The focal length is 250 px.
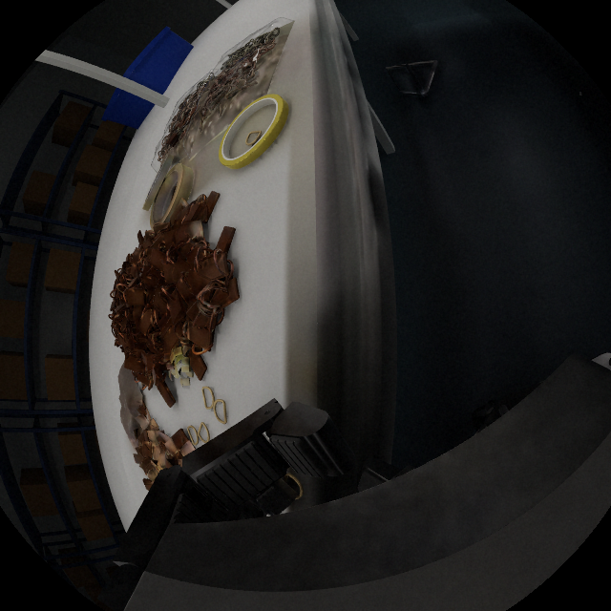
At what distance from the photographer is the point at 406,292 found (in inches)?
32.34

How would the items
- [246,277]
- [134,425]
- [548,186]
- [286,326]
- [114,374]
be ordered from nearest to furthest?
[286,326] < [246,277] < [134,425] < [114,374] < [548,186]

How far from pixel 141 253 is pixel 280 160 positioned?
0.738 ft

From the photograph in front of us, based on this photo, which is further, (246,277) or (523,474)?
(246,277)

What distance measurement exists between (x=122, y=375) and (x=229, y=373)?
0.988ft

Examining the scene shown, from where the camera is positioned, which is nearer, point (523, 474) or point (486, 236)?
point (523, 474)

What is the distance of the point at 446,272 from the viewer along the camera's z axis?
0.743 metres

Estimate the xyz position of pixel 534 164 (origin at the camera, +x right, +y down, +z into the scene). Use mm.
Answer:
(825, -508, 535)

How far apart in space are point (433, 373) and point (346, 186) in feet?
2.485

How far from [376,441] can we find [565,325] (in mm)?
827

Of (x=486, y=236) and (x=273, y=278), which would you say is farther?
(x=486, y=236)

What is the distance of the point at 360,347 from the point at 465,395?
73.8 centimetres

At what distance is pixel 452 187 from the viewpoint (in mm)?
736

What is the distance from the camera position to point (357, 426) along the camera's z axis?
0.513 ft

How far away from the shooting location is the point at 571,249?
471 mm

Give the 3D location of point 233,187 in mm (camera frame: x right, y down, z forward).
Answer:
(-68, -111, 212)

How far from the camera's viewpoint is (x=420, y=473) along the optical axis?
0.030 metres

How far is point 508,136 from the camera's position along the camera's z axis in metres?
0.585

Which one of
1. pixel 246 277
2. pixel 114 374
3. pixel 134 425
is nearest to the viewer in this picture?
pixel 246 277

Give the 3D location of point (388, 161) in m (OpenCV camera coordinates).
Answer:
(0.343, -0.596, 0.890)

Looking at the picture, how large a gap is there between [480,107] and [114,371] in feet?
5.060

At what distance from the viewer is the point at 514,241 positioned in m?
0.604

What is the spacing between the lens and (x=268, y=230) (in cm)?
17.6
